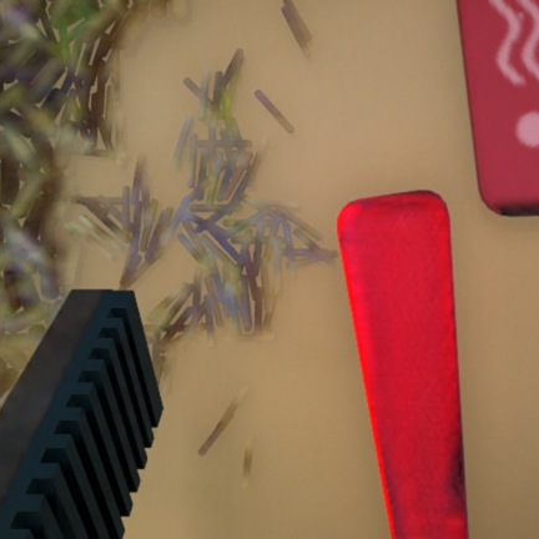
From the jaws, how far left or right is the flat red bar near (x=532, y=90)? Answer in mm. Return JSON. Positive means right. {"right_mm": 31}
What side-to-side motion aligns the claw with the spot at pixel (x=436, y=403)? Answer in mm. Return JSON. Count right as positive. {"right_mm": 13}
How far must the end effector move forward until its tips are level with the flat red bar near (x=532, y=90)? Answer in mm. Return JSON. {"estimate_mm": 51}
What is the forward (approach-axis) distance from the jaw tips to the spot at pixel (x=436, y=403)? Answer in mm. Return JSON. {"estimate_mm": 17}
